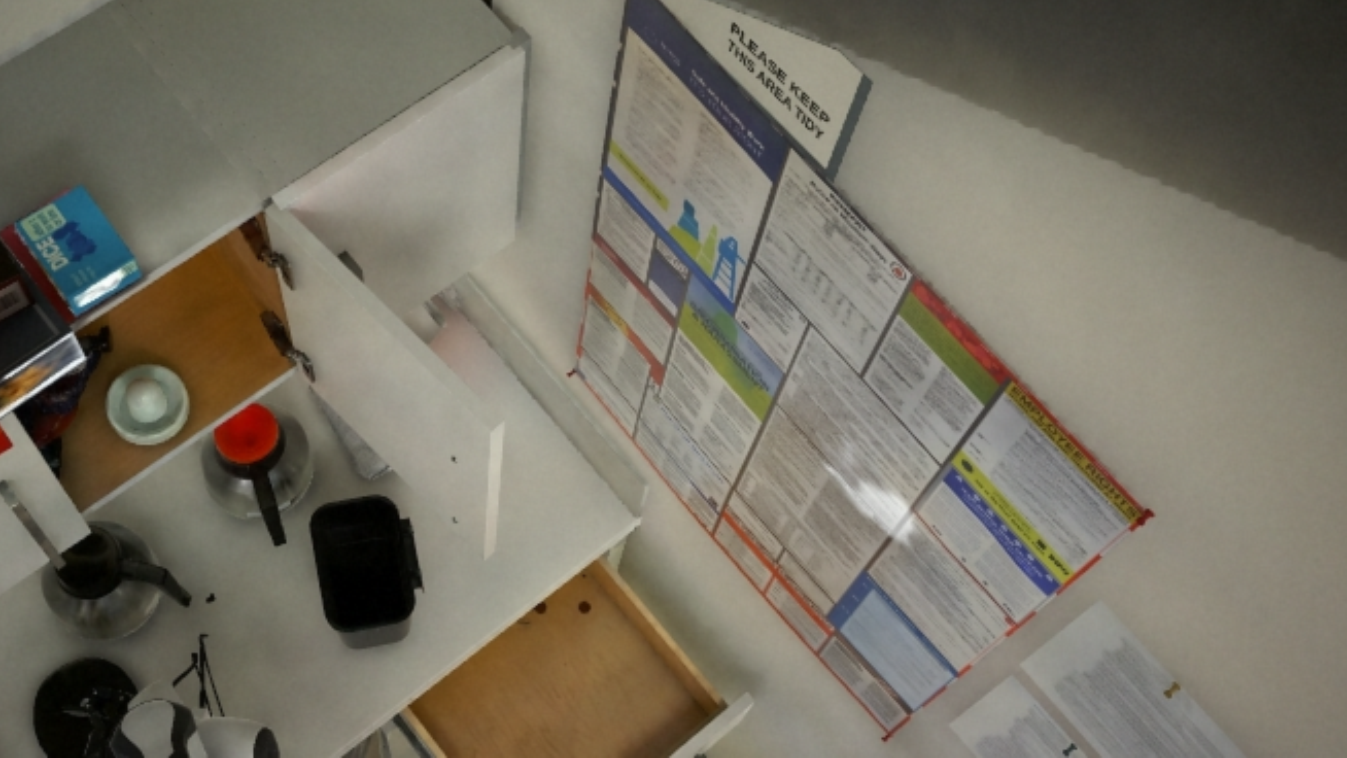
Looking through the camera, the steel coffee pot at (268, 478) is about 247 cm away.
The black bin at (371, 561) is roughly 15 cm across.
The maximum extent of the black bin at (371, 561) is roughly 22 cm.
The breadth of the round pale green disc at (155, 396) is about 10 cm.
